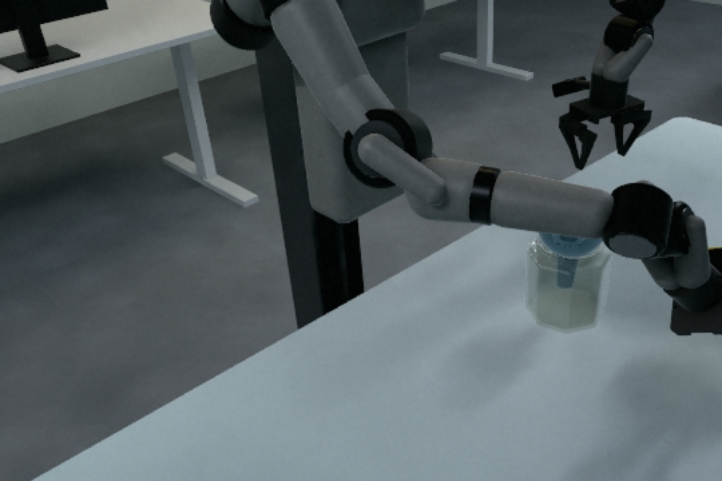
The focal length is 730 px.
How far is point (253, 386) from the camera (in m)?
0.99
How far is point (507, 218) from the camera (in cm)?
77.2
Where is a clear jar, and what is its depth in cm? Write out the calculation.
Position in the image: (560, 298)
Edges: (525, 281), (608, 290)
Size in the image = sqrt((608 - 525)^2 + (290 - 281)^2) = 83 px
Actual size ≈ 11.8 cm
Depth = focal length * actual size / size in the image = 730 * 11.8 / 83 = 103.8 cm
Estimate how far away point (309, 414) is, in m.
0.94
